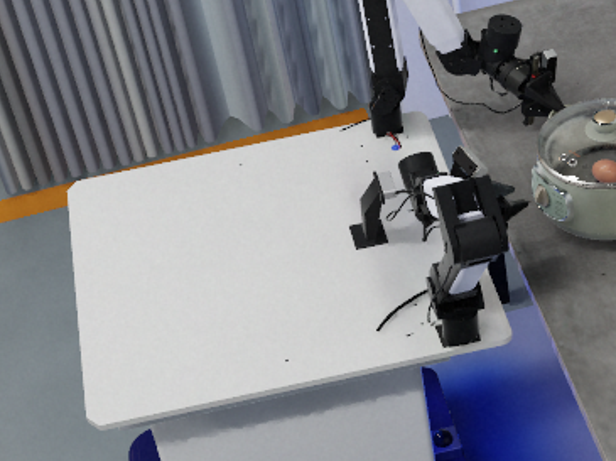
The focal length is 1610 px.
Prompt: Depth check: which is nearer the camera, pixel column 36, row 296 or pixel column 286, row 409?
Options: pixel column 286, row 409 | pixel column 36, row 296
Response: pixel column 286, row 409

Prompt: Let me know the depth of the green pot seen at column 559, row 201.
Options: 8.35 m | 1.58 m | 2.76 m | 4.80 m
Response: 2.76 m

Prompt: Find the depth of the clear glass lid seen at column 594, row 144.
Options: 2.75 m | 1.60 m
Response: 2.75 m

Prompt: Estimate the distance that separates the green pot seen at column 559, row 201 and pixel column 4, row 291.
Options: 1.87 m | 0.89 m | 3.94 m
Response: 1.87 m

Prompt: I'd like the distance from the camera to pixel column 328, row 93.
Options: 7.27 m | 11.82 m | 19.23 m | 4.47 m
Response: 4.47 m

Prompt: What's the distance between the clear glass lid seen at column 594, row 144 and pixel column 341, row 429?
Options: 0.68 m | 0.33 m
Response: 0.68 m

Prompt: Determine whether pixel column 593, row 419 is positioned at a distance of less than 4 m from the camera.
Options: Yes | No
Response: Yes

